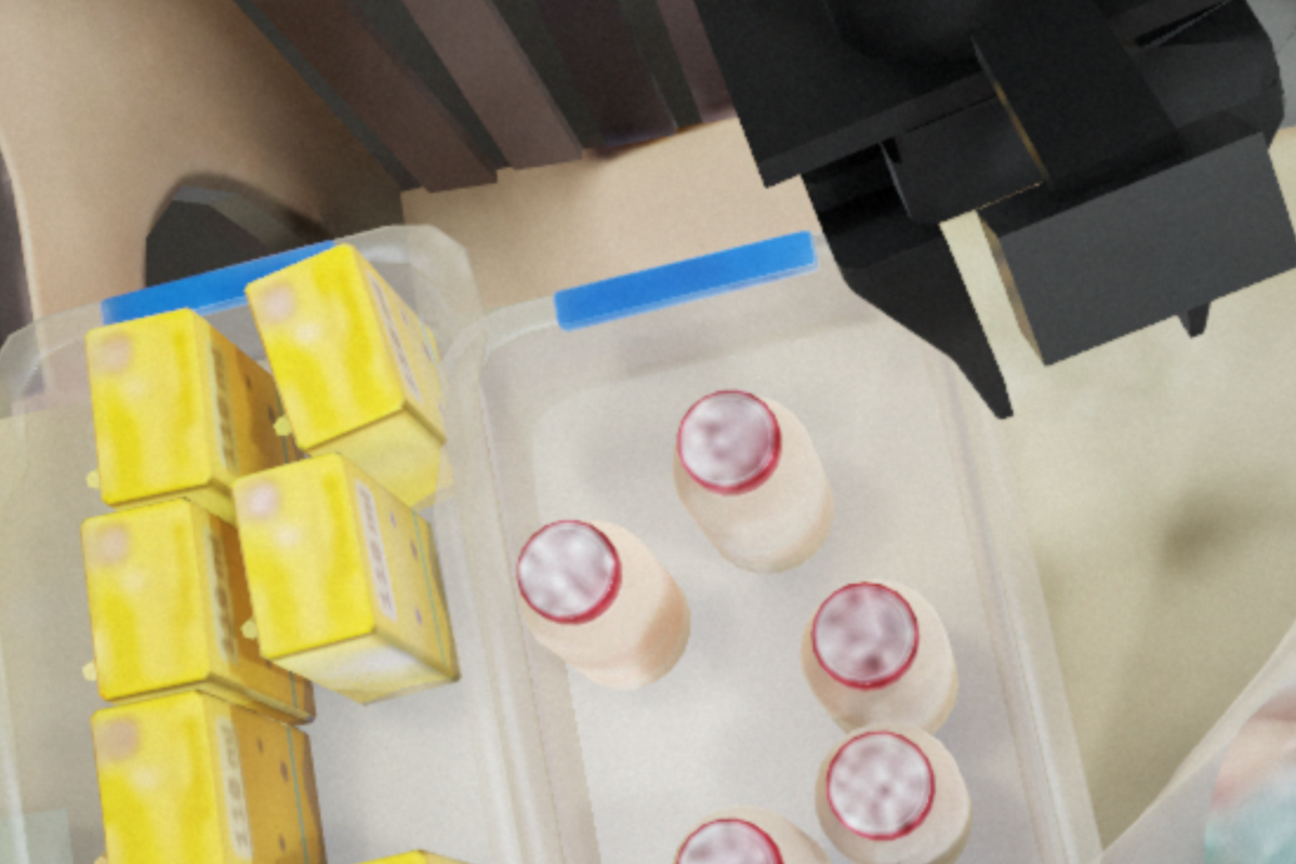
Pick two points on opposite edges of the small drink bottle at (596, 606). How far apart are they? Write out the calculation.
Actual size: about 3.6 cm
Edge pixels: (552, 651), (651, 553)
Apparent size = sqrt((651 - 552)^2 + (651 - 553)^2) = 139 px
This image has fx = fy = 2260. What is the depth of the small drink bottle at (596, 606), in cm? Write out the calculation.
Depth = focal length * actual size / apparent size = 2260 * 3.6 / 139 = 58.5 cm
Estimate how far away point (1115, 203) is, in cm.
34.4
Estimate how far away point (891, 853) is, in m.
0.544
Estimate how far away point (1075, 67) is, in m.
0.365
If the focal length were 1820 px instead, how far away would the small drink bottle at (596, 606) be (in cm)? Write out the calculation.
Depth = focal length * actual size / apparent size = 1820 * 3.6 / 139 = 47.1 cm
